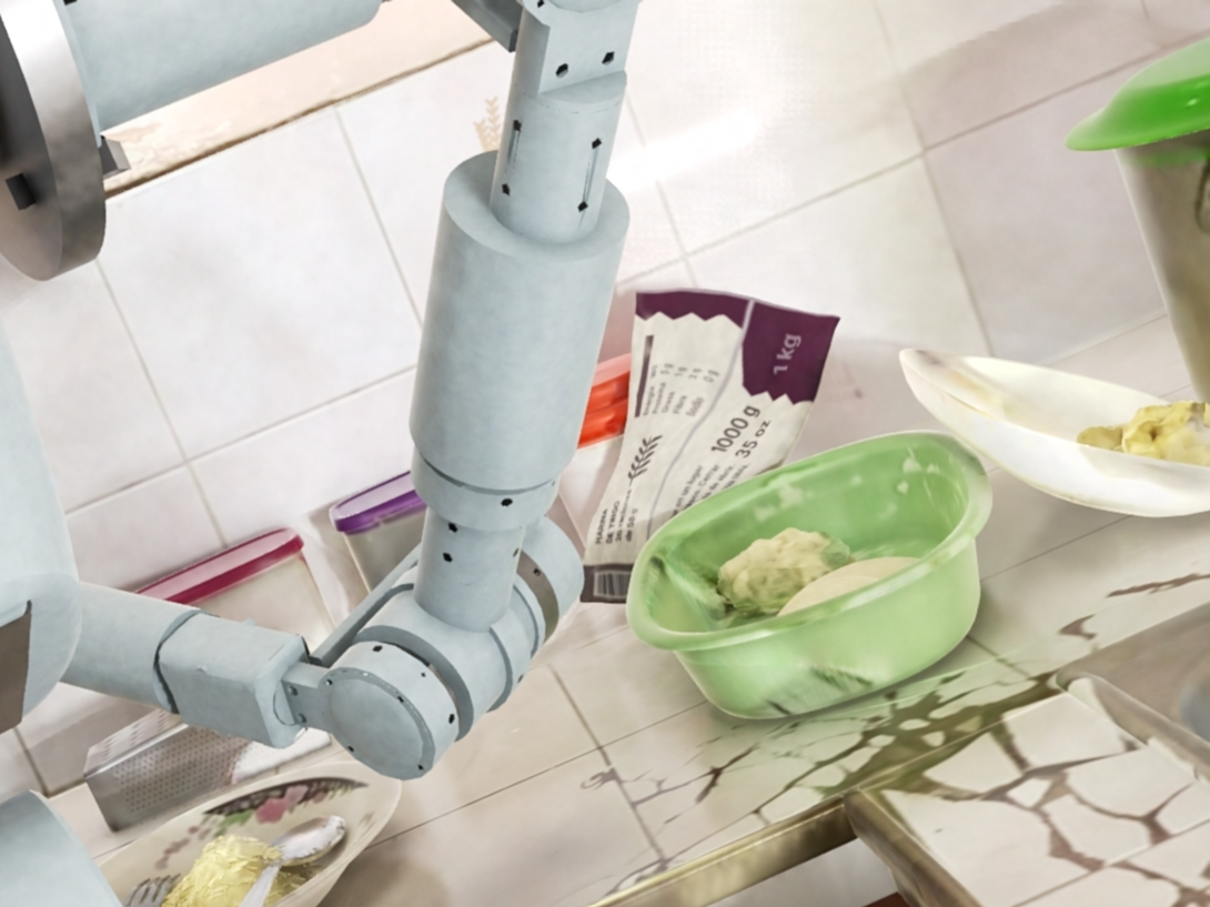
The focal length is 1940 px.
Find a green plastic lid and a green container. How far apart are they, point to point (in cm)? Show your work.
Green plastic lid: at (1159, 100), depth ≈ 107.9 cm
Green container: at (900, 491), depth ≈ 125.3 cm
Difference across the image ≈ 23.9 cm
Depth difference = 125.3 − 107.9 = 17.4 cm
Straight-line distance = √(difference across the image² + depth difference²) = √(23.9² + 17.4²) = 29.6 cm
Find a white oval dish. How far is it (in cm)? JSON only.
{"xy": [1031, 442], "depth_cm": 104.5}
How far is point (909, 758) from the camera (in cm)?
94.0
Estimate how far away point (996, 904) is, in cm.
77.8
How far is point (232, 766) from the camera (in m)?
1.334
